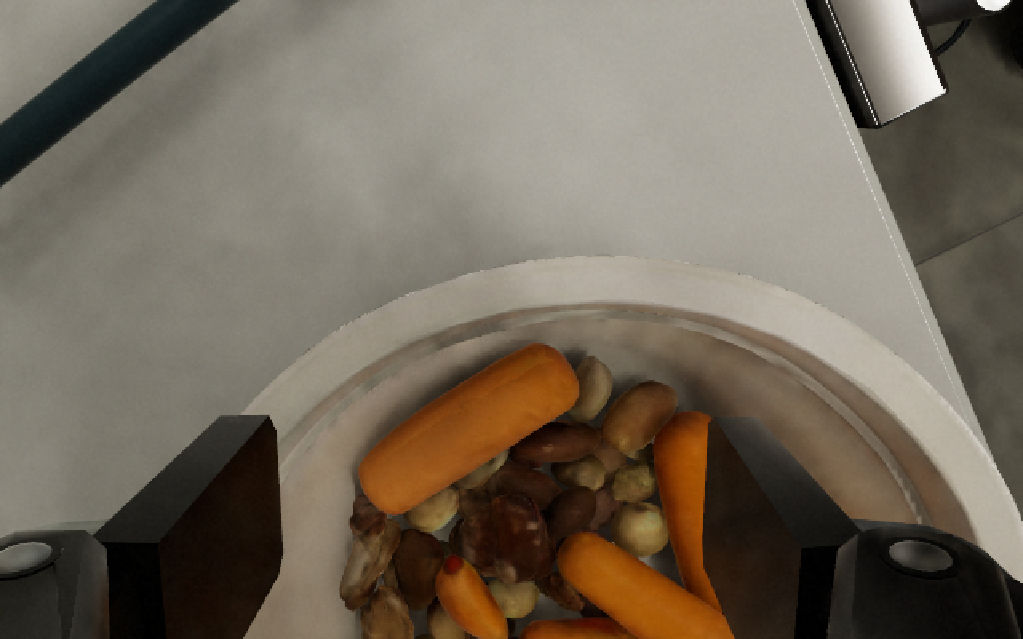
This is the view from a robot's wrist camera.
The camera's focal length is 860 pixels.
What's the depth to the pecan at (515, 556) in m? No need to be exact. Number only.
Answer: 0.19
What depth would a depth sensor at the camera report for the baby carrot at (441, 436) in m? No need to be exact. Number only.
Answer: 0.18
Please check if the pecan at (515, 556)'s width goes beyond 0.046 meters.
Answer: no
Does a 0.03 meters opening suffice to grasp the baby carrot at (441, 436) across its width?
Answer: yes
